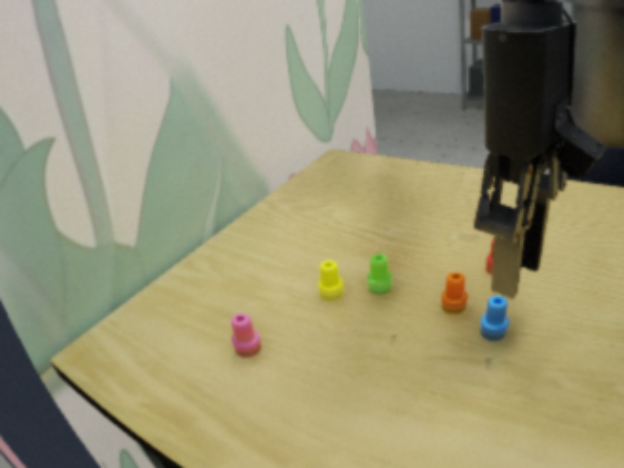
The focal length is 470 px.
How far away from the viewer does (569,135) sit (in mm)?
271

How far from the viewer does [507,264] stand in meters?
0.333

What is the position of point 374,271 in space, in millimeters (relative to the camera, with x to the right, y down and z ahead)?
(63, 39, 474)

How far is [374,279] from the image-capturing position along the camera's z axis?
0.478 m

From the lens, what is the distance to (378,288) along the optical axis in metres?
0.479

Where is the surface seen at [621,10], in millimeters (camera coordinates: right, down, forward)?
(458, -311, 529)

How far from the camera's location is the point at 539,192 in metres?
0.335

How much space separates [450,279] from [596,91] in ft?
1.476

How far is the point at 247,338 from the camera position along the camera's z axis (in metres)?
0.417

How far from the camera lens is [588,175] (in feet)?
2.240

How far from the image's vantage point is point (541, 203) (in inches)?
13.30

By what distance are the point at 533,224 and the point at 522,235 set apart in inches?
1.70

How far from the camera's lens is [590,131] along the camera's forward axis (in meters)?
0.657

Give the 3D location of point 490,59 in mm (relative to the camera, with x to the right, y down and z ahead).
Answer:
(107, -102, 253)
